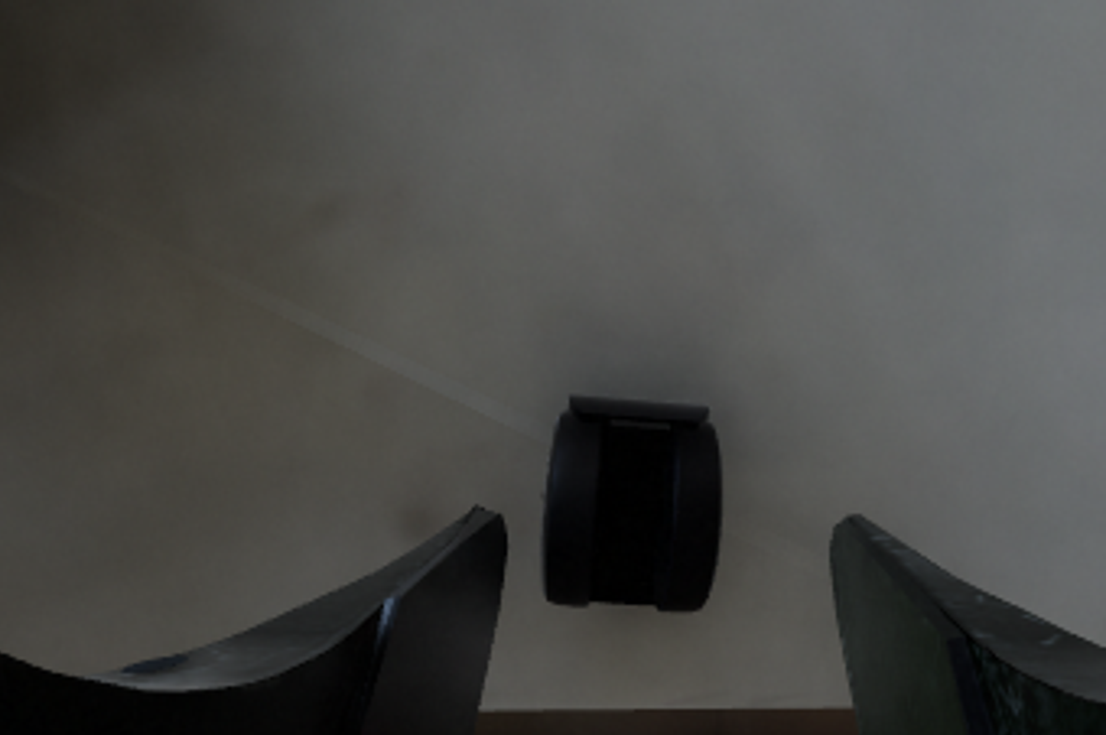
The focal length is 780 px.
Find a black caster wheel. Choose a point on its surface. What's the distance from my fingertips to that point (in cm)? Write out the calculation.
Where the fingertips would meet: at (664, 508), depth ≈ 14.4 cm
Black caster wheel: at (626, 463), depth ≈ 15.7 cm
Forward = object depth - fingertip depth = 15.7 - 14.4 = 1.3 cm
Right of the fingertips ≈ -0.7 cm
Down from the fingertips ≈ -0.8 cm
Total distance = sqrt(forward^2 + right^2 + down^2) = sqrt(1.3^2 + (-0.7)^2 + (-0.8)^2) = 1.7 cm
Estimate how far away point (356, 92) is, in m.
0.171
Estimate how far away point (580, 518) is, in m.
0.147
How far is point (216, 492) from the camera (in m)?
0.211
